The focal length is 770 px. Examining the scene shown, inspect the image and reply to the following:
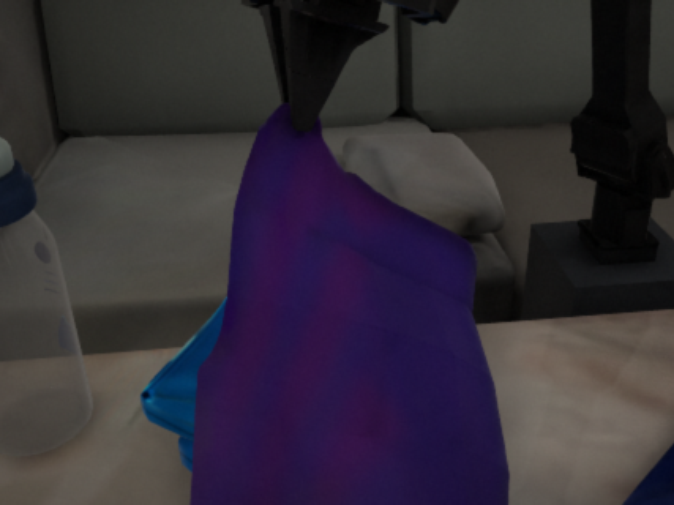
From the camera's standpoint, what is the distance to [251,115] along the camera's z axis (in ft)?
4.460

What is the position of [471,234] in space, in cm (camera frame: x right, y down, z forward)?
(17.3, -2.3, 99.2)

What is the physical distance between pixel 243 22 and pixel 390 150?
381 millimetres

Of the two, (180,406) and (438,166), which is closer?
(180,406)

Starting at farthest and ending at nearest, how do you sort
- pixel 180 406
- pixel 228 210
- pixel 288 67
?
pixel 228 210 > pixel 180 406 > pixel 288 67

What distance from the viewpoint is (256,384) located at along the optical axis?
0.411 meters

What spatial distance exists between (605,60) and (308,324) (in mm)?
424

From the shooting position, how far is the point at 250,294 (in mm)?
423

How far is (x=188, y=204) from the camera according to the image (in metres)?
1.118

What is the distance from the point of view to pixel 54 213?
1076 mm

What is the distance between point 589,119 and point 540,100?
697mm

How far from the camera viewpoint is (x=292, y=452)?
16.04 inches

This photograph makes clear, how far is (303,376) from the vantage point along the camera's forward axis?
421 mm

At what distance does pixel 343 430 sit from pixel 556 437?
0.225 m

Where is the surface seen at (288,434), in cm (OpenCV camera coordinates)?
(-2.6, 9.7, 41.0)

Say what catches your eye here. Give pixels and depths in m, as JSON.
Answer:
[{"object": "clear water bottle", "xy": [19, 347], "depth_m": 0.521}, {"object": "purple garment", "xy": [330, 387], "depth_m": 0.423}]

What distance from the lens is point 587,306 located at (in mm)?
770

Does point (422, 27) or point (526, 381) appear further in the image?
point (422, 27)
